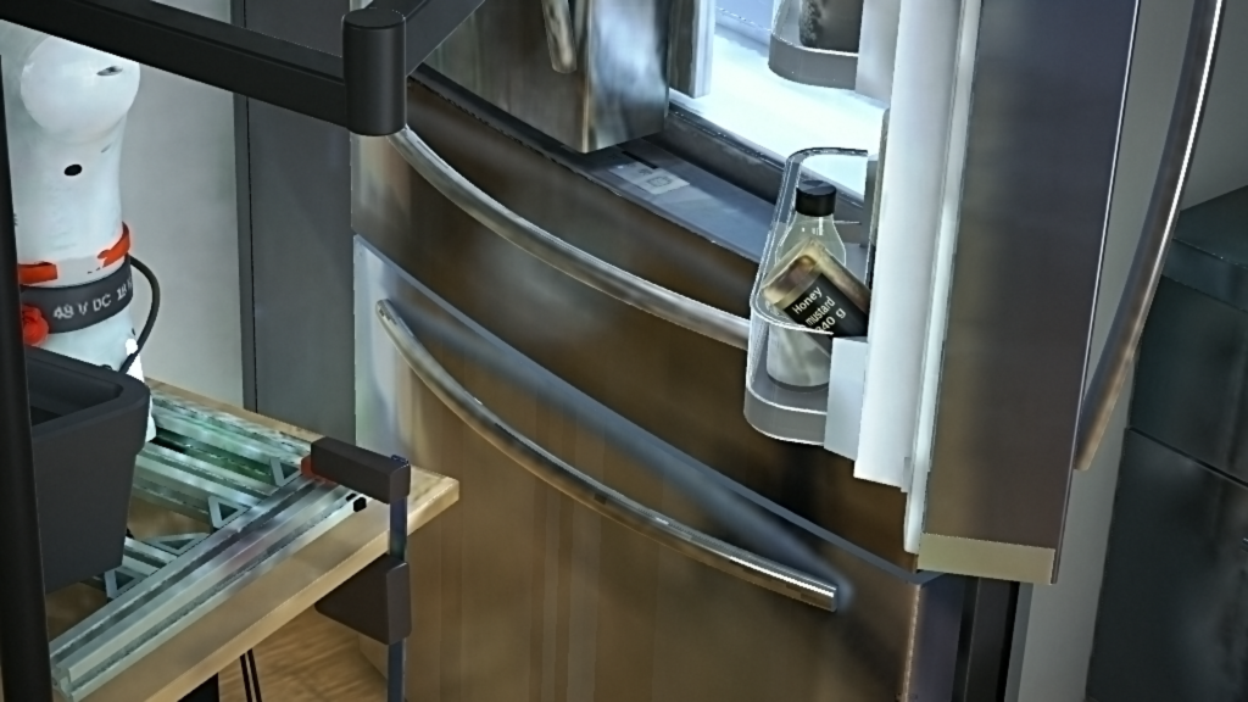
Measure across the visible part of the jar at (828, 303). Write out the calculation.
Physical size ≈ 6.0 cm
Edge pixels: (802, 279), (862, 336)
Apparent size = √((862 - 802)² + (336 - 279)²) = 83 px
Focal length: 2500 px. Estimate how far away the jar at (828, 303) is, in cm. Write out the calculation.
Distance = focal length · physical size / apparent size = 2500 · 6.0 / 83 = 180.7 cm
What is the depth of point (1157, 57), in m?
2.153
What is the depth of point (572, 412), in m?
2.569
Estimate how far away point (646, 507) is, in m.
2.453
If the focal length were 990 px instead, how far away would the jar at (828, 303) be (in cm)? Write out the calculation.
Distance = focal length · physical size / apparent size = 990 · 6.0 / 83 = 71.6 cm
